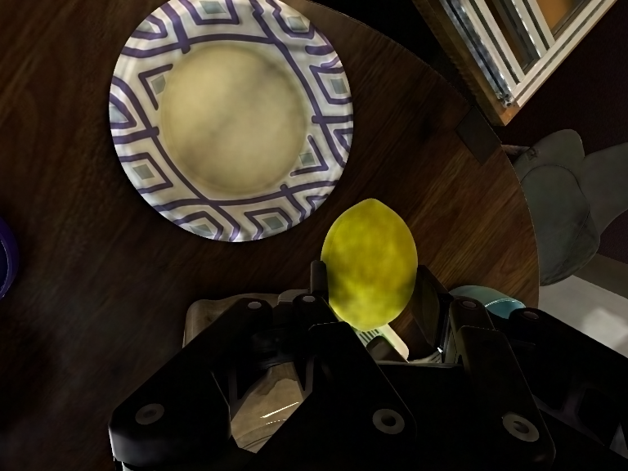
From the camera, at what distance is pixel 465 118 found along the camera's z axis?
30.3cm

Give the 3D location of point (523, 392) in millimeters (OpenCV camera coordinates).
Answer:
(46, 34, 75)

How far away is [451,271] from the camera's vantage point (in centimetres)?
36.2

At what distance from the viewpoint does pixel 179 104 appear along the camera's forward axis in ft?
0.75

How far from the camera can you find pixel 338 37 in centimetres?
24.8

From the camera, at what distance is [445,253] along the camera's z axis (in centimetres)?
35.1

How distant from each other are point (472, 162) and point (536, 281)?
0.19 metres

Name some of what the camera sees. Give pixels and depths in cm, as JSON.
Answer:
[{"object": "patterned bowl", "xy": [220, 101], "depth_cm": 23.7}, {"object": "yellow lemon", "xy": [374, 242], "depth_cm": 14.6}]

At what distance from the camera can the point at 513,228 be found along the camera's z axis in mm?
370

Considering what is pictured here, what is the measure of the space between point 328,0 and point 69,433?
1.27 metres

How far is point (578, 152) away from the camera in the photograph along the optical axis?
1205 mm

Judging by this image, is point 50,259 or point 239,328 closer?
point 239,328

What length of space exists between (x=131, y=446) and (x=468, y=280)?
14.55 inches

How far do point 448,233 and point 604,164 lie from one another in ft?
4.25

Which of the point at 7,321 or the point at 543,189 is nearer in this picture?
the point at 7,321

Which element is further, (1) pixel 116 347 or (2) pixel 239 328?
(1) pixel 116 347

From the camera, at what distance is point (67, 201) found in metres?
0.23

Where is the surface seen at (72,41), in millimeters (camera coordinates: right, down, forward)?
(-141, -114, 202)
